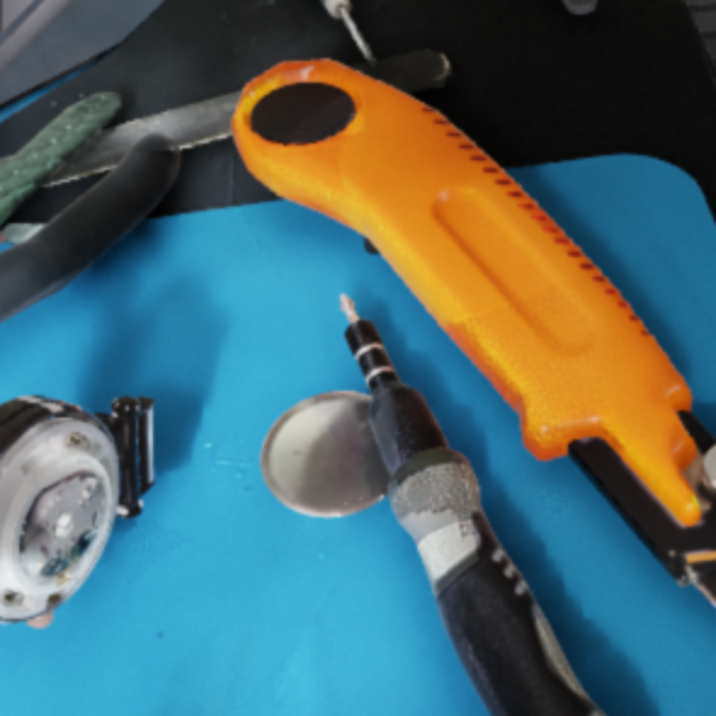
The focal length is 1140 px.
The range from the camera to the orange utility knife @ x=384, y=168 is 24 cm.
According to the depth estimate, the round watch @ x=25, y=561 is 17 cm from the camera.
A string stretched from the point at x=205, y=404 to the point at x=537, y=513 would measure 7 cm.
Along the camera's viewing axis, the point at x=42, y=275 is 24 cm out.
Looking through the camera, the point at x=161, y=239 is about 26 cm away.
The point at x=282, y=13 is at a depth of 33 cm.
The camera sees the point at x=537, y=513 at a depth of 20 cm.
